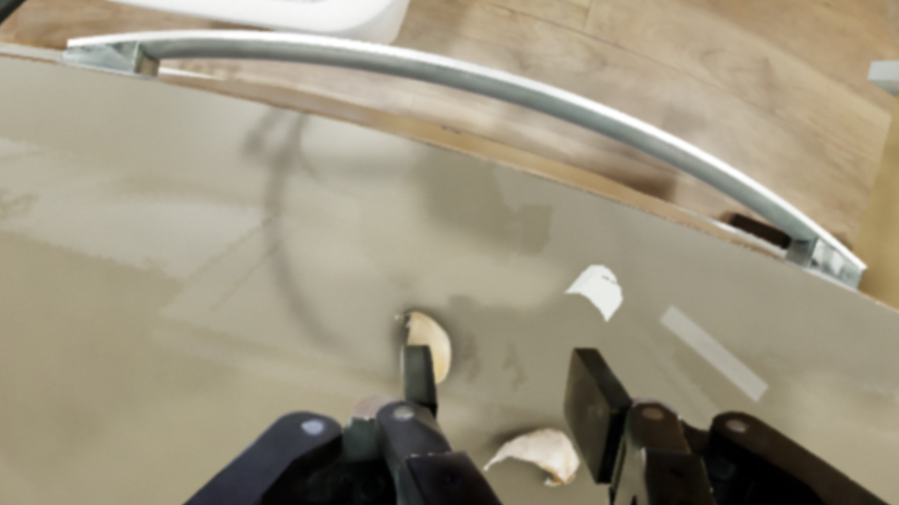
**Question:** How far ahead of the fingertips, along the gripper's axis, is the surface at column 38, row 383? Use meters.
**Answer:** Around 0.089 meters

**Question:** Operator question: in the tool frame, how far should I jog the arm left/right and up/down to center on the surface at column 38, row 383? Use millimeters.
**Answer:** 216 millimeters to the left and 54 millimeters down

